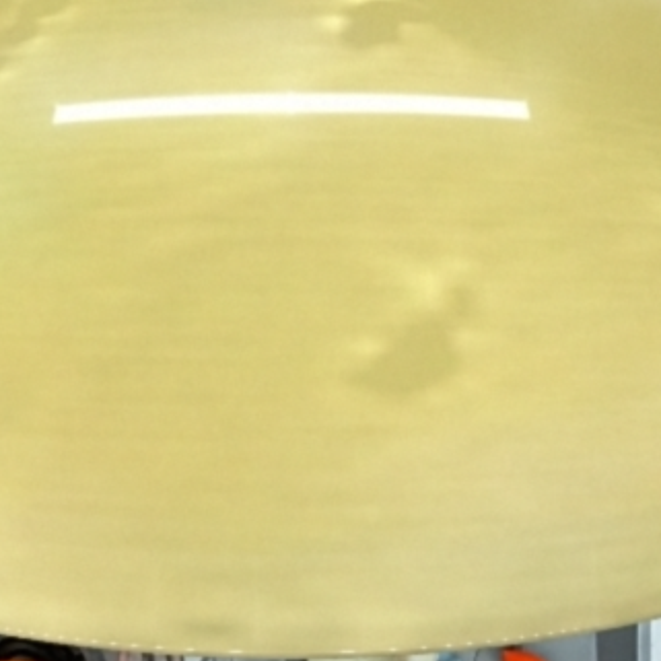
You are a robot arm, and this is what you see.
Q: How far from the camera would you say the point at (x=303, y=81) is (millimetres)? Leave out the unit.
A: 93
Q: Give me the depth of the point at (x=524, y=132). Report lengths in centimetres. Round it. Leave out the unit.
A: 9
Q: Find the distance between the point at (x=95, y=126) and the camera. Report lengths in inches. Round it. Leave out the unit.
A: 3
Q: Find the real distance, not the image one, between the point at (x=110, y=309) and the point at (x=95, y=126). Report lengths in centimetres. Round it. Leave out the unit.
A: 3
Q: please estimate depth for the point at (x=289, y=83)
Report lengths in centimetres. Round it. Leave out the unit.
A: 9
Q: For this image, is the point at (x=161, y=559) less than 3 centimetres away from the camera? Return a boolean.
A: False
